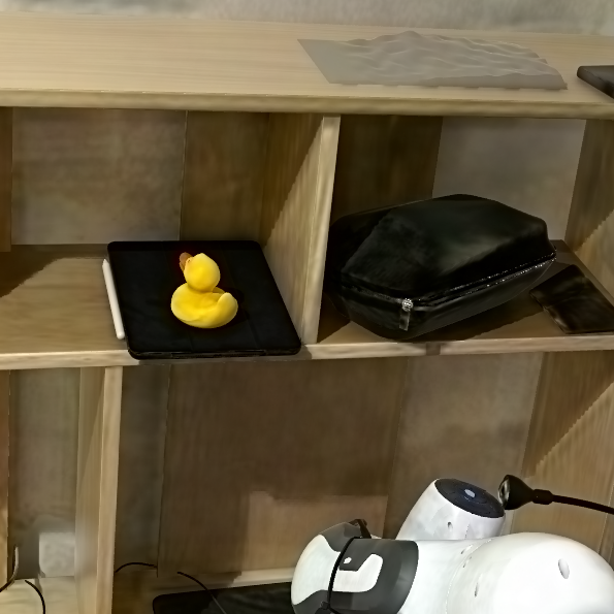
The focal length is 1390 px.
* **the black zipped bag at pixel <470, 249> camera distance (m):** 1.44
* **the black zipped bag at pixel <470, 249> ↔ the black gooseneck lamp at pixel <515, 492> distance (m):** 0.28
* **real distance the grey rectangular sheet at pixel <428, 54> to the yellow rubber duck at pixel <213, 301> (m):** 0.34
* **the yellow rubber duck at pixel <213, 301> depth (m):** 1.43
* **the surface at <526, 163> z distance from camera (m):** 1.73
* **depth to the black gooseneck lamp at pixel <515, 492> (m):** 1.28
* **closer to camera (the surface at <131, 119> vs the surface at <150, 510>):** surface at <131, 119>
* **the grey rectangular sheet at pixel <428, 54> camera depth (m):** 1.44
